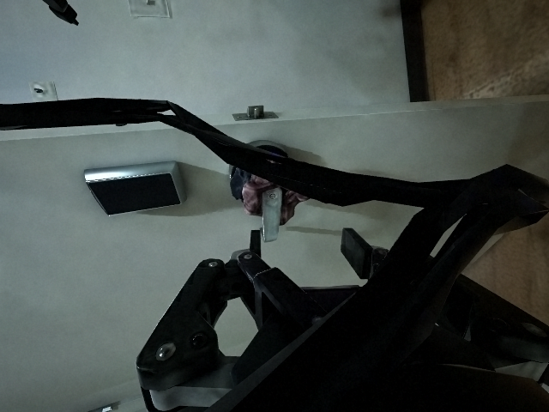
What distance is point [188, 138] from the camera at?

I'd say 9.7 inches.

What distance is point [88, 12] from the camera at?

I'd say 26.2 inches.

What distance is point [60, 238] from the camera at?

I'd say 11.0 inches.

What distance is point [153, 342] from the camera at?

I'd say 2.6 inches.

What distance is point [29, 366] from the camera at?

I'd say 17.4 inches.

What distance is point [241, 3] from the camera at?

I'd say 30.5 inches.

